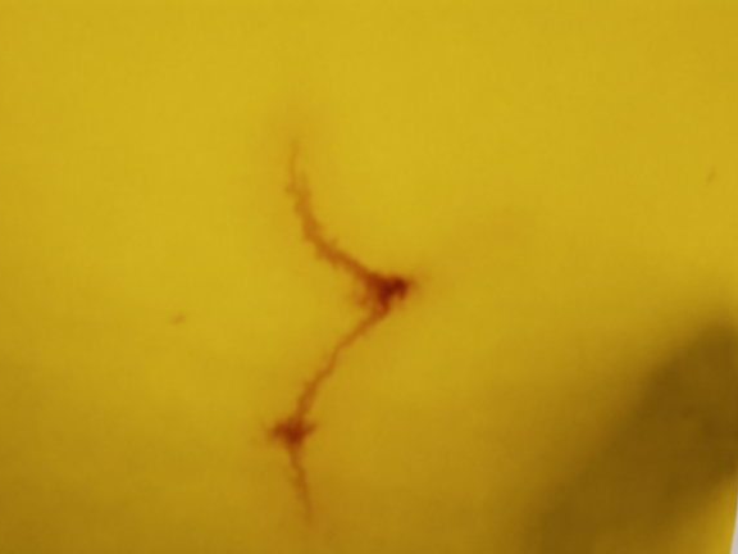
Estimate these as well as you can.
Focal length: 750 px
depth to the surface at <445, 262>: 8.3 cm
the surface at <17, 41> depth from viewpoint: 7.3 cm
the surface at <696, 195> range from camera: 8.7 cm
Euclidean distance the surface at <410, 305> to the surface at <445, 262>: 0.6 cm
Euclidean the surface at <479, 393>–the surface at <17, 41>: 6.1 cm
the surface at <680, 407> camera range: 9.0 cm
